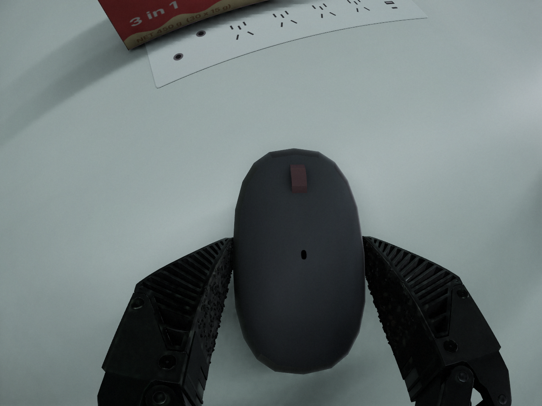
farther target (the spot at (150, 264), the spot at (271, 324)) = spot at (150, 264)
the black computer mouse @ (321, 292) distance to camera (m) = 0.100
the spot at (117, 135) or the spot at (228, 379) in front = spot at (228, 379)
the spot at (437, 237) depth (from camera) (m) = 0.170
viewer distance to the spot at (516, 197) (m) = 0.176
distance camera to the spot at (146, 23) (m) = 0.190
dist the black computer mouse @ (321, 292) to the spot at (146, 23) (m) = 0.246
